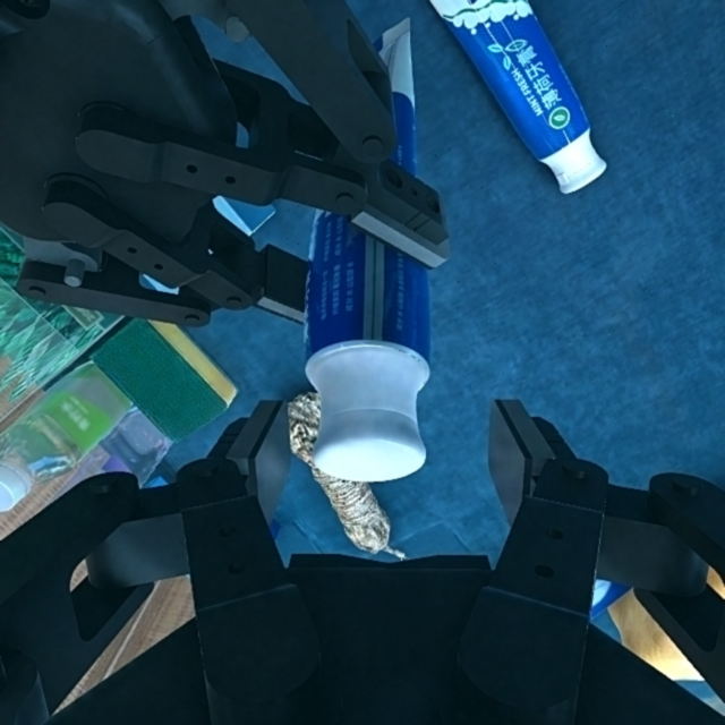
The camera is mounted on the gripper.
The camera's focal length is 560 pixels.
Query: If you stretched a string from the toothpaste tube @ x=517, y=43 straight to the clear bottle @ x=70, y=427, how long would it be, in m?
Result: 0.413 meters
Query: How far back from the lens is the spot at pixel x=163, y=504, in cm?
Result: 11.0 centimeters
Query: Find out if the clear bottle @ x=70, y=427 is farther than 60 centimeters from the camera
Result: No
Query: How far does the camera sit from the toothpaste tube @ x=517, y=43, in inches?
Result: 13.3 inches
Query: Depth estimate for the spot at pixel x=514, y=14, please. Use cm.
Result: 33.6 centimeters
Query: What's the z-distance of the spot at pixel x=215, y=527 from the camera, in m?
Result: 0.085 meters
